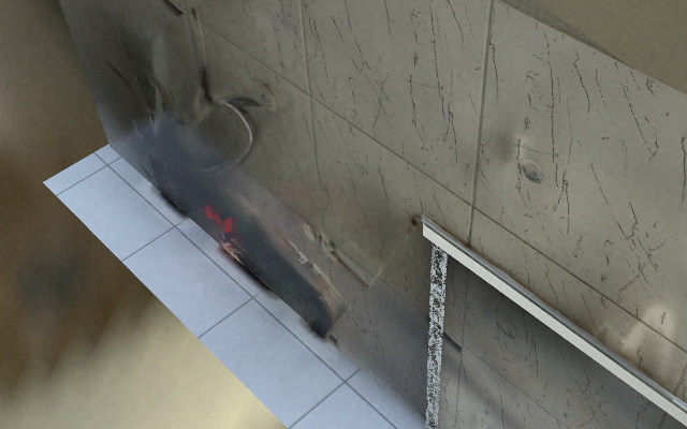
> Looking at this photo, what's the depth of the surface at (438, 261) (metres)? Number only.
1.93
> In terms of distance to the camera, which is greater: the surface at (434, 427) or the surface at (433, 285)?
surface at (434, 427)
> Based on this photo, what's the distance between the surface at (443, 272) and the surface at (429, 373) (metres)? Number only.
0.46
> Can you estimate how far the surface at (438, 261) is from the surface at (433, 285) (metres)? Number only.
0.10
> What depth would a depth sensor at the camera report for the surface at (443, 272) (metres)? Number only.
1.94
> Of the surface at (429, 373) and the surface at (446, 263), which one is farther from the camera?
surface at (429, 373)
